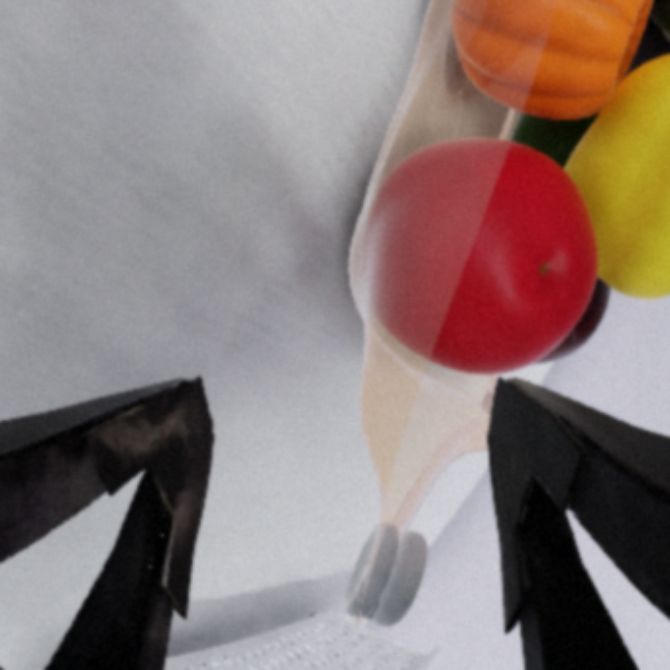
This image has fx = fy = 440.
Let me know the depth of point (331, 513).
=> 25.4 cm.
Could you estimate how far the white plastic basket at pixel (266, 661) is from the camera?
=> 22.5 cm.
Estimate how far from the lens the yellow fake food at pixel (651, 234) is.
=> 11.4 cm.
